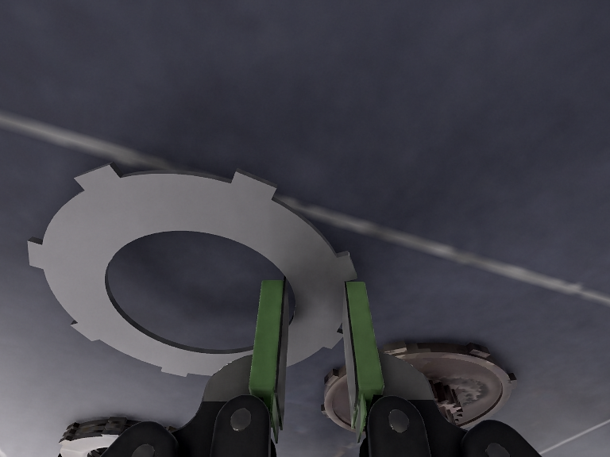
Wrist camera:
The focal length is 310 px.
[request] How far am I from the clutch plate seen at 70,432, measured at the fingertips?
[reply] Approximately 23.0 cm.
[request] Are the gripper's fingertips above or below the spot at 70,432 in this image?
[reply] Above.
